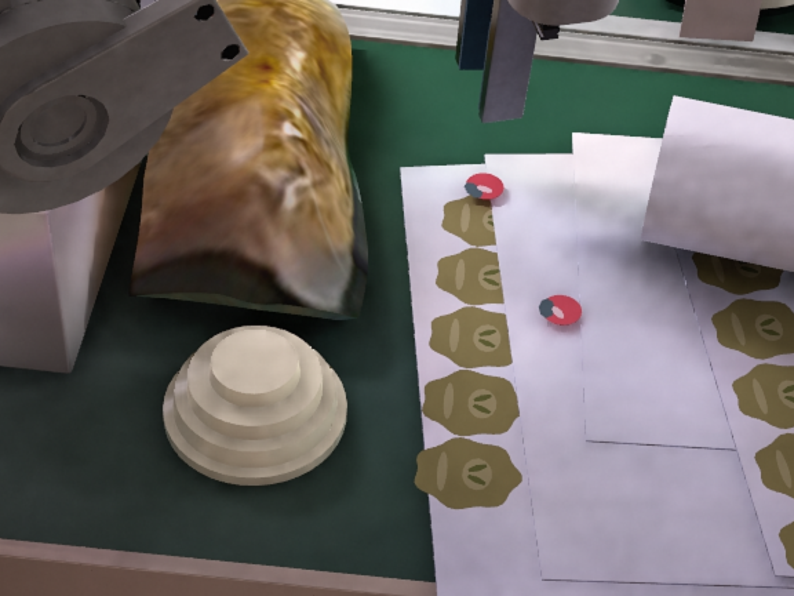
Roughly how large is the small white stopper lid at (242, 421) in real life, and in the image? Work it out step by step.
Actual span ≈ 6.7 cm
Edge pixels: (195, 469), (314, 350)
Span in the image = √((314 - 195)² + (469 - 350)²) = 168 px
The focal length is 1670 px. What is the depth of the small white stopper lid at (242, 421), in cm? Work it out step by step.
Distance from the camera = focal length · actual span / span in the image = 1670 · 6.7 / 168 = 66.6 cm
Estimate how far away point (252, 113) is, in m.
0.719
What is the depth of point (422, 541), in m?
0.645
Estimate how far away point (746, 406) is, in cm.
69.7
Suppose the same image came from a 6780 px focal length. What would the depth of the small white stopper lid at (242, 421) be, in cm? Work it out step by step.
Distance from the camera = focal length · actual span / span in the image = 6780 · 6.7 / 168 = 270.4 cm
